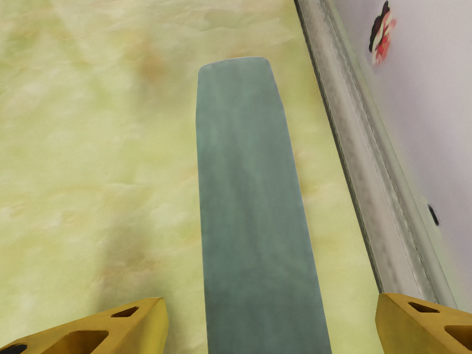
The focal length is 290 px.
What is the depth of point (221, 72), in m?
0.101
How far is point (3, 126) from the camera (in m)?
0.184
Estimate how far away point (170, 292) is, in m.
0.130
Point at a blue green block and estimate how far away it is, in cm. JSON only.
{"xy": [251, 125], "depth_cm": 9.1}
